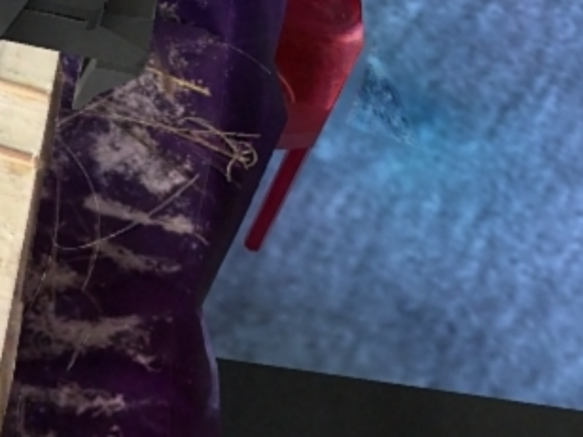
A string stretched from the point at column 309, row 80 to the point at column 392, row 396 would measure thirty-one centimetres.
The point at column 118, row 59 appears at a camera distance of fifty-nine centimetres.
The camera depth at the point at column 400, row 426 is one hundred sixteen centimetres.
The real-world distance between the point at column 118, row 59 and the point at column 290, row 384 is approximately fifty-nine centimetres.
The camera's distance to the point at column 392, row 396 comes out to one hundred seventeen centimetres.
